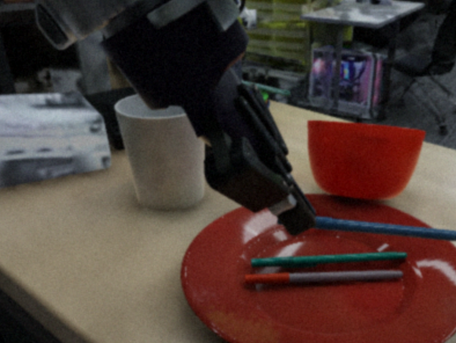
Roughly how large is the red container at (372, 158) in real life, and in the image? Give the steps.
Physical size ≈ 12.2 cm
Edge pixels: (309, 155), (416, 166)
Apparent size = √((416 − 309)² + (166 − 155)²) = 108 px
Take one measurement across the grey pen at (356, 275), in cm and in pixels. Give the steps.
Physical size ≈ 10.8 cm
Edge pixels: (289, 277), (402, 274)
Apparent size = √((402 − 289)² + (277 − 274)²) = 113 px
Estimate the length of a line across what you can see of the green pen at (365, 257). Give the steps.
Physical size ≈ 11.2 cm
Edge pixels: (294, 261), (407, 255)
Apparent size = √((407 − 294)² + (261 − 255)²) = 113 px
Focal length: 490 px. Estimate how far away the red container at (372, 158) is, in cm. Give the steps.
Depth = focal length × physical size / apparent size = 490 × 12.2 / 108 = 55.4 cm
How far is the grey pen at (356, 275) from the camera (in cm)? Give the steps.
Depth = focal length × physical size / apparent size = 490 × 10.8 / 113 = 46.8 cm
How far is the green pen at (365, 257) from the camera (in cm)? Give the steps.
Depth = focal length × physical size / apparent size = 490 × 11.2 / 113 = 48.6 cm
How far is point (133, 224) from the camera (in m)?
0.550
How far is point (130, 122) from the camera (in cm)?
51.4
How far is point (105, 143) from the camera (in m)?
0.653
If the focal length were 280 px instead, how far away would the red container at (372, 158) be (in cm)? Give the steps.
Depth = focal length × physical size / apparent size = 280 × 12.2 / 108 = 31.6 cm
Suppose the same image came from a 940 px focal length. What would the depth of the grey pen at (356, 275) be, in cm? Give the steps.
Depth = focal length × physical size / apparent size = 940 × 10.8 / 113 = 89.8 cm
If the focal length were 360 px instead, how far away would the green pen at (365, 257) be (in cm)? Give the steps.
Depth = focal length × physical size / apparent size = 360 × 11.2 / 113 = 35.7 cm
